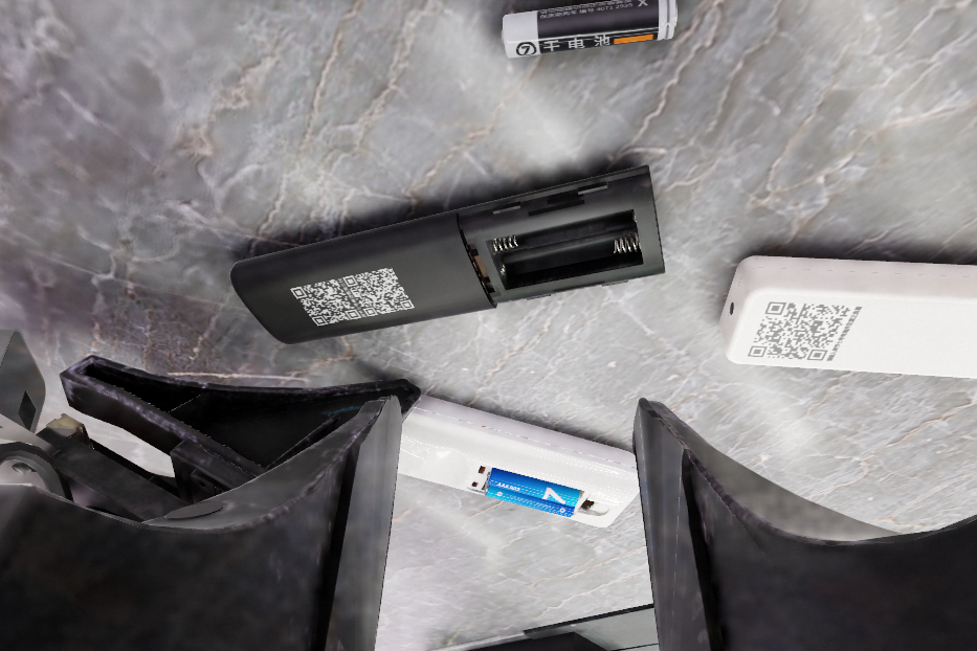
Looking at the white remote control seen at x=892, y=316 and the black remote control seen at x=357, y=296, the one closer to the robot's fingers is the black remote control.
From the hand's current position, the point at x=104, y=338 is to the left.
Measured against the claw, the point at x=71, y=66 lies left.
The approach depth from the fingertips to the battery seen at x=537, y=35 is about 65 mm.
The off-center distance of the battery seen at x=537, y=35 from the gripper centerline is 4 mm to the right.
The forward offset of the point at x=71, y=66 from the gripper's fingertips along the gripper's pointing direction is 84 mm.
